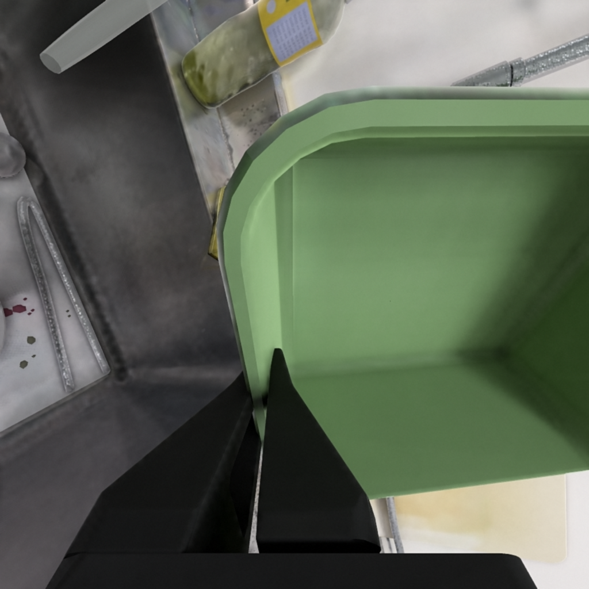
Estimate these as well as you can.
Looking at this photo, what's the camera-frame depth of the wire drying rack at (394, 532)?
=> 40.4 cm
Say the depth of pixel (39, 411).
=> 33.4 cm
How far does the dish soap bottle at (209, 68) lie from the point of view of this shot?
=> 27.9 cm
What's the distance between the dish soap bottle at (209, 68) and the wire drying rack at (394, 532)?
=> 72.7 cm
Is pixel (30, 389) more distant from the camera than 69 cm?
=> no
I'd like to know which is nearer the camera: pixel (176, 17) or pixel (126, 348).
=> pixel (176, 17)
